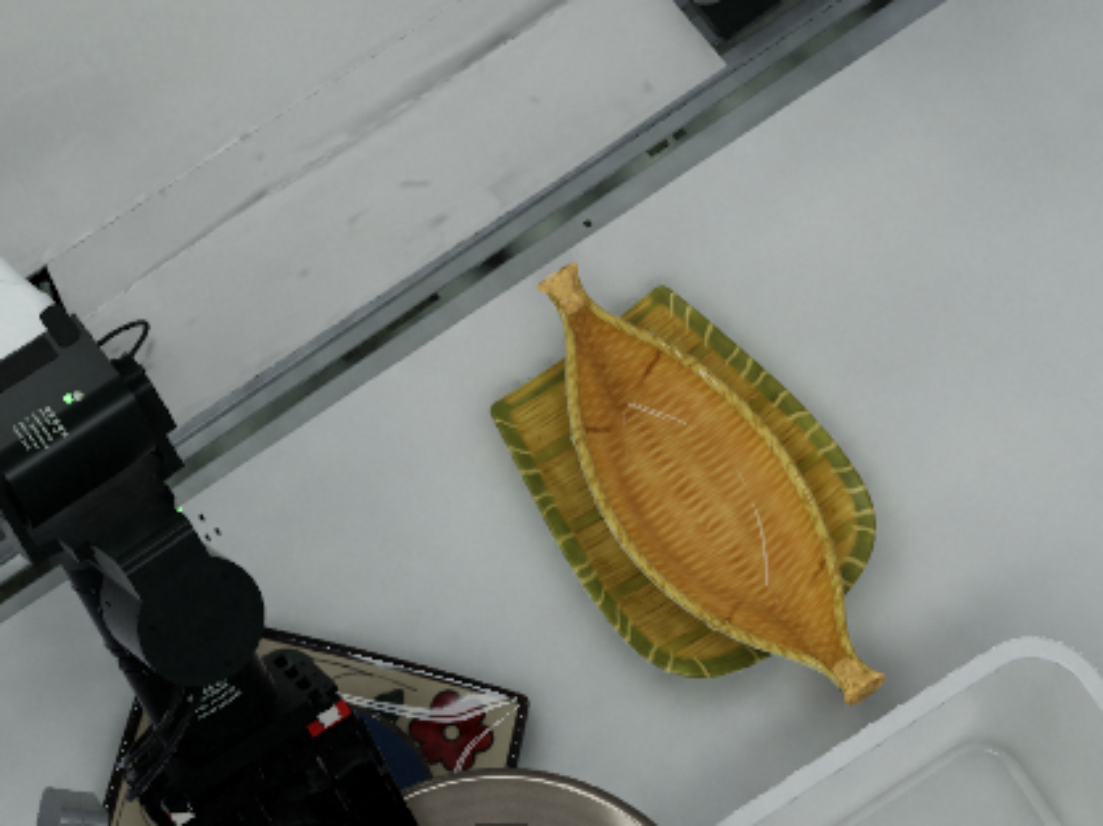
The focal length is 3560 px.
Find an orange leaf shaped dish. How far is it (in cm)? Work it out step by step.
Pixel: (695, 484)
Edge pixels: (541, 281), (857, 702)
Size in the image = √((857 - 541)² + (702 - 281)²) = 526 px
Physical size ≈ 29.6 cm
Depth = focal length × physical size / size in the image = 3560 × 29.6 / 526 = 200.3 cm
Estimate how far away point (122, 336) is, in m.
2.06
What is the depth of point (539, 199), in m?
2.13
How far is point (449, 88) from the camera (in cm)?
214.3
